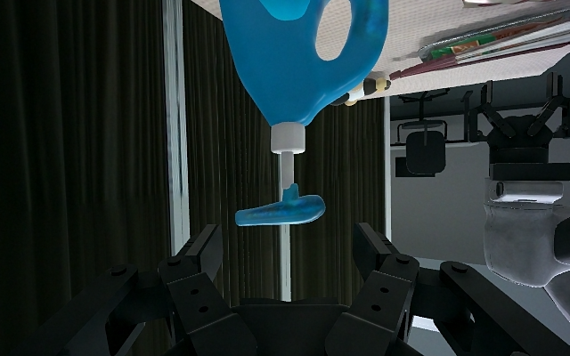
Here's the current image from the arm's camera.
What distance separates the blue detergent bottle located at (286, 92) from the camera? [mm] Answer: 196 millimeters
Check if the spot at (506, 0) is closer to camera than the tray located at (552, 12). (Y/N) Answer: Y
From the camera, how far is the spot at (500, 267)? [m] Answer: 0.445 meters
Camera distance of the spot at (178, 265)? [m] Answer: 0.103 meters
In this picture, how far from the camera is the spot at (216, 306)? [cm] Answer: 7.3 centimeters
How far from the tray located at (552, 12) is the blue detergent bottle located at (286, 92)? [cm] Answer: 52.8 centimeters
